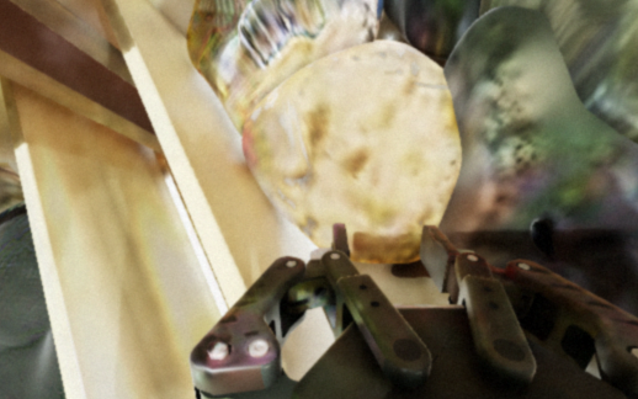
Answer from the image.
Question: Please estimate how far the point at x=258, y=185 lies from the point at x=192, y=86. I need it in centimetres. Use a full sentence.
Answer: Measured point to point, the point at x=258, y=185 and the point at x=192, y=86 are 10.5 cm apart.

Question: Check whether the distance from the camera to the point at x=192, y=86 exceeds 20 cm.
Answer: yes

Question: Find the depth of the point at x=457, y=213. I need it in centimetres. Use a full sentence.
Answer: The camera sees the point at x=457, y=213 at a depth of 20.2 cm.

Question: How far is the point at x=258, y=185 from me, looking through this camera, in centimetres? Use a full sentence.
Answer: The point at x=258, y=185 is at a depth of 25.9 cm.

